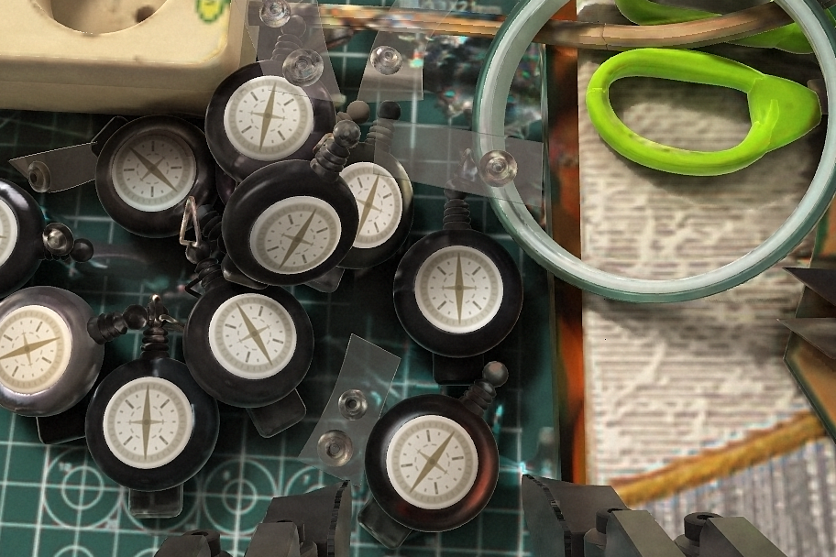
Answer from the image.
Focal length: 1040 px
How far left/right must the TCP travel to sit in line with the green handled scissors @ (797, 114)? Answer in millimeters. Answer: right by 86
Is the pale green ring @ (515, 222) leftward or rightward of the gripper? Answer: right
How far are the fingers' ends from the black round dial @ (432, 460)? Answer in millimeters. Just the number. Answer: 19
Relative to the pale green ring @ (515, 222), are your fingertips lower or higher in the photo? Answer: lower
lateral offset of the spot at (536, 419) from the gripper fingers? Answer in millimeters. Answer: right by 27
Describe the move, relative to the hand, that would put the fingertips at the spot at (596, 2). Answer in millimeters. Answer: right by 42, up by 114 and forward by 40
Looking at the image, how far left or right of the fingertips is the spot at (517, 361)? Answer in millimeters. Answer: right by 23
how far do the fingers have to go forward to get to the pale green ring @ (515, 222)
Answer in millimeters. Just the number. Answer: 26
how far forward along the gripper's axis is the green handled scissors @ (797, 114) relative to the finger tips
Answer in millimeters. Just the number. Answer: 20
